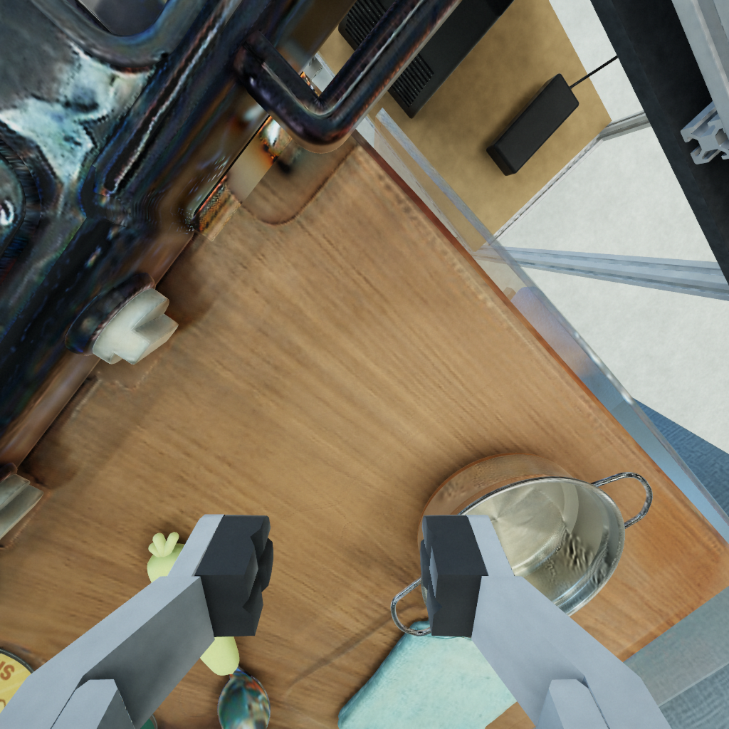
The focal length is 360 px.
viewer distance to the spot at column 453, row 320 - 15.4 centimetres
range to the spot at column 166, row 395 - 14.9 centimetres
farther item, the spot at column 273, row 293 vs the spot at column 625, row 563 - the spot at column 625, row 563
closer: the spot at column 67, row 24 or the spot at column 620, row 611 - the spot at column 67, row 24
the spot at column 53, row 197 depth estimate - 8.3 centimetres
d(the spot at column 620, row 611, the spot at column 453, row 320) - 24.4 centimetres
